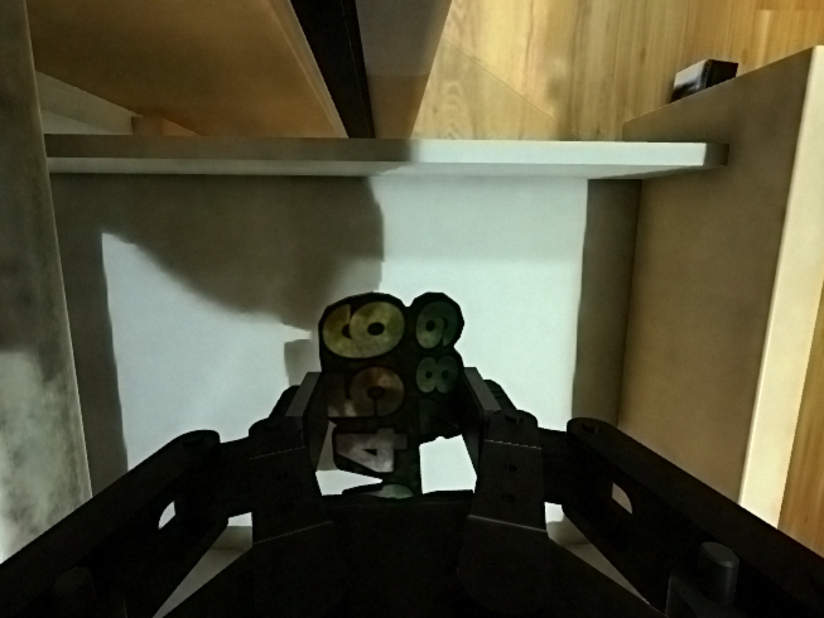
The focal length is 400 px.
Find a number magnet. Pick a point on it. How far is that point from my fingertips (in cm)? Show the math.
Where the fingertips would meet: pixel (392, 399), depth ~ 14.9 cm
Number magnet: pixel (400, 360), depth ~ 14.5 cm
Ahead = object depth - fingertip depth = 14.5 - 14.9 = -0.4 cm
Right of the fingertips ~ 0.3 cm
Down from the fingertips ~ -1.5 cm
Straight-line distance = sqrt(ahead**2 + right**2 + down**2) = sqrt((-0.4)**2 + 0.3**2 + (-1.5)**2) = 1.6 cm
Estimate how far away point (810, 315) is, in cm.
15.3
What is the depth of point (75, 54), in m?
0.167
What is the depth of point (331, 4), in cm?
23.3
